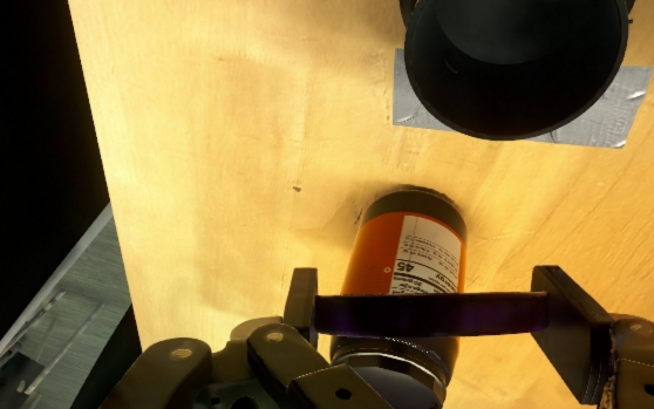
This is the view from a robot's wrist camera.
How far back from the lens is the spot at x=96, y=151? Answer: 91.0 centimetres or so.
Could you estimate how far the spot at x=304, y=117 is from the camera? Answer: Depth: 32.6 centimetres.
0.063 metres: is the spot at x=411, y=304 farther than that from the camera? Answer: yes
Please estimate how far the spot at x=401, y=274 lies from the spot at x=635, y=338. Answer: It's about 17.7 centimetres.
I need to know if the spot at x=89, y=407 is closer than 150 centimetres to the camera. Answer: yes
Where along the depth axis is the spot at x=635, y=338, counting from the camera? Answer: I'd say 11.0 centimetres.
